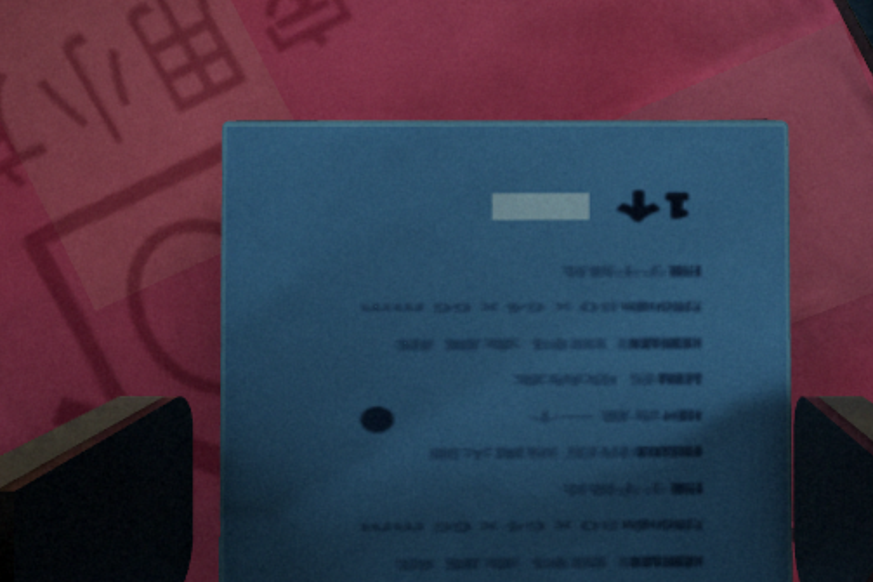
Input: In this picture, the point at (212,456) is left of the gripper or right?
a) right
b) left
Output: b)
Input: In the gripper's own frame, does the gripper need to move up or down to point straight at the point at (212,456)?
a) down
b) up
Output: a)
